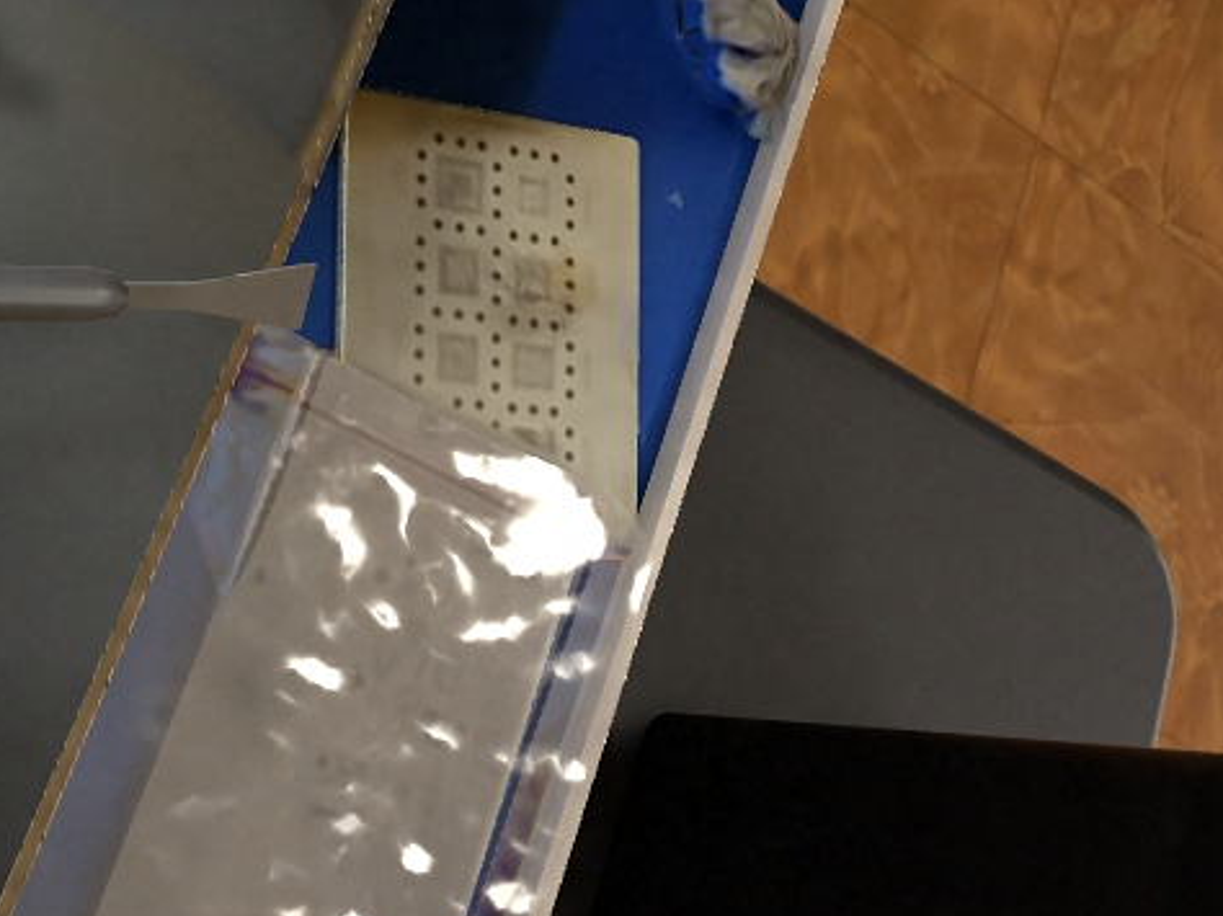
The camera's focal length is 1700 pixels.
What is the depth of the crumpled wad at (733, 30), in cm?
40.0
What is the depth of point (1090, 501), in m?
0.896
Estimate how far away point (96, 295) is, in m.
0.219
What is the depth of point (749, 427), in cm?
79.8
